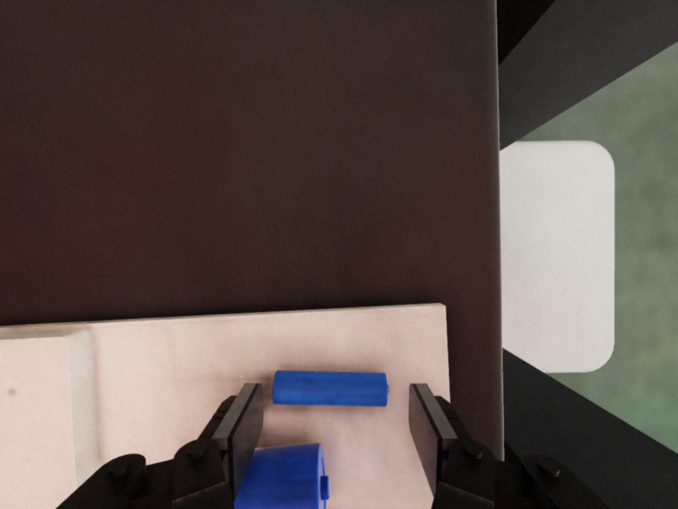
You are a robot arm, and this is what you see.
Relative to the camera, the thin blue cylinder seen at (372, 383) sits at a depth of 13.2 cm.
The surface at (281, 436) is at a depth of 14.5 cm.
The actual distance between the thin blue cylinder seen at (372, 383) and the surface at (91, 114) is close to 18.4 cm.
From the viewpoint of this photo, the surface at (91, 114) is 15.0 cm away.
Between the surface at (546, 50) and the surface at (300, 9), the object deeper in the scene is the surface at (546, 50).
